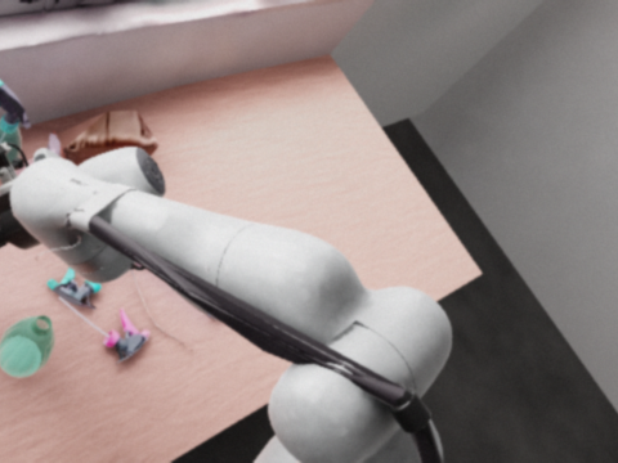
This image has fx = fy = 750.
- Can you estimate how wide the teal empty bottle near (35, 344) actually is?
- 0.08 m.
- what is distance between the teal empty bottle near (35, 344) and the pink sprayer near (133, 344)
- 0.23 m.
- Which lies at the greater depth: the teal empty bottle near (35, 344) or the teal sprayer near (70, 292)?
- The teal sprayer.
